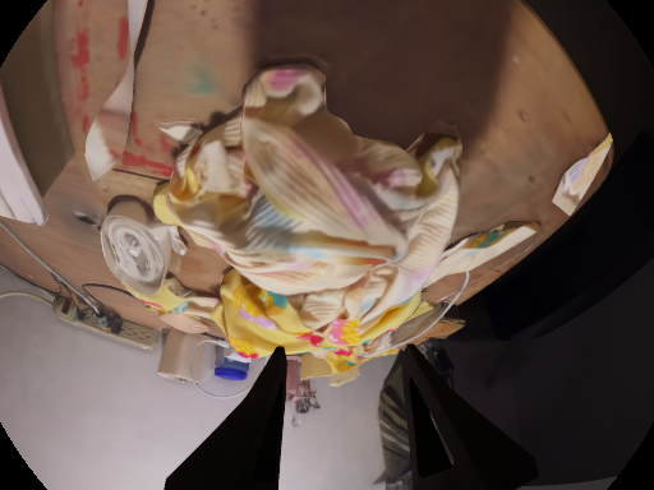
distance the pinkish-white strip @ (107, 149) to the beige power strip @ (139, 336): 42.3cm
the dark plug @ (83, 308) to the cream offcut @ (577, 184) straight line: 74.9cm
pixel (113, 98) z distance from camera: 8.6cm
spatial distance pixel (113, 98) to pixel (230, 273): 18.2cm
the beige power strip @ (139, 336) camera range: 38.4cm
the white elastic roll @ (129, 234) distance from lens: 16.3cm
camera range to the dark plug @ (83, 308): 33.0cm
